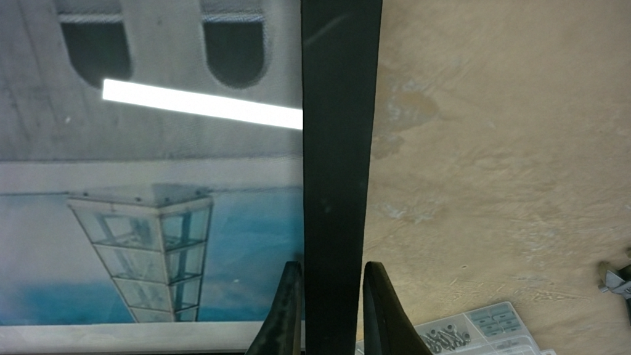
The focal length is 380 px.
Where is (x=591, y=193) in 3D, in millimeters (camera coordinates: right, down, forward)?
(178, 11, 244)

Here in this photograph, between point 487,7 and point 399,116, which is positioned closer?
point 487,7

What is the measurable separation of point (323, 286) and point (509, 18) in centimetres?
14.0

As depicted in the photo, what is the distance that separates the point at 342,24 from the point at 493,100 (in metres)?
0.133

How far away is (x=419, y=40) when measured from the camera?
17.3cm

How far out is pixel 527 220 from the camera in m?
0.263

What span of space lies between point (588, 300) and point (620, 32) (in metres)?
0.267

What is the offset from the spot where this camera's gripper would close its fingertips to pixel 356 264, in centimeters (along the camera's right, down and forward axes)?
(0.8, -1.2, -1.1)

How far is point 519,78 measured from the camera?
18.7 cm

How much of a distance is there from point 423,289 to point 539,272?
93mm

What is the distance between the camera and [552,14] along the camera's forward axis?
165 mm

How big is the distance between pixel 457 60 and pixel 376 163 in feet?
0.239

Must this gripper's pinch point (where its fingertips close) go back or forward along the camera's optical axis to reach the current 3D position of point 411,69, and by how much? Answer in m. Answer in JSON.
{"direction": "forward", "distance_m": 0.043}

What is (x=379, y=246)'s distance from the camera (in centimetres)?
28.3

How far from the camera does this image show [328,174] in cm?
11.3

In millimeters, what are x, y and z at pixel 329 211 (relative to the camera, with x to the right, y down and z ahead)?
(4, 11, 119)

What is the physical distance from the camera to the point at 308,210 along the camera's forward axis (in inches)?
4.66

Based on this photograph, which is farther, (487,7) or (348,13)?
(487,7)

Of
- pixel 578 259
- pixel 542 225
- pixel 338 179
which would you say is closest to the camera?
pixel 338 179

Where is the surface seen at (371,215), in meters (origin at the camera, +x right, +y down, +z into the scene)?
(0.038, 0.026, 0.258)

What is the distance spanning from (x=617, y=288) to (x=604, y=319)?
88 mm

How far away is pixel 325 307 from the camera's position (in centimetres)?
13.8

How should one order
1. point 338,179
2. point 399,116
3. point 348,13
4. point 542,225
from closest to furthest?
point 348,13, point 338,179, point 399,116, point 542,225

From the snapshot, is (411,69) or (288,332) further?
(411,69)

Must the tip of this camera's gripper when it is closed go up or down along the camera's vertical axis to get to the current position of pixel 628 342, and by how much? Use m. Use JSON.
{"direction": "down", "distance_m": 0.136}

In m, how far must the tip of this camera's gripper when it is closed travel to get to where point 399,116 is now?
0.104

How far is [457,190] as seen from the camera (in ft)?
0.792
